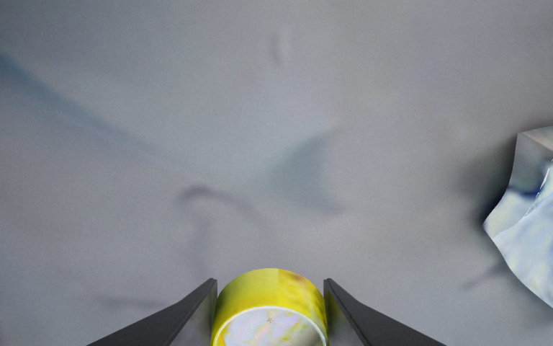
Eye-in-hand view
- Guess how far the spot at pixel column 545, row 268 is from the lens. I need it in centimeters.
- 21.1 centimeters
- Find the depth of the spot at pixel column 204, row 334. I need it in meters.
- 0.130 meters
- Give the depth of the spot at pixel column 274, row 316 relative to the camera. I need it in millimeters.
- 151 millimeters
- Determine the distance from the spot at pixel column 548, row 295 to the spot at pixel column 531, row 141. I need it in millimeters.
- 80 millimeters
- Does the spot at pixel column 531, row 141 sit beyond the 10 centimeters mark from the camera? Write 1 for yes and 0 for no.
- 1
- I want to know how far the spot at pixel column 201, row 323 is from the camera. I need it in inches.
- 4.9 inches
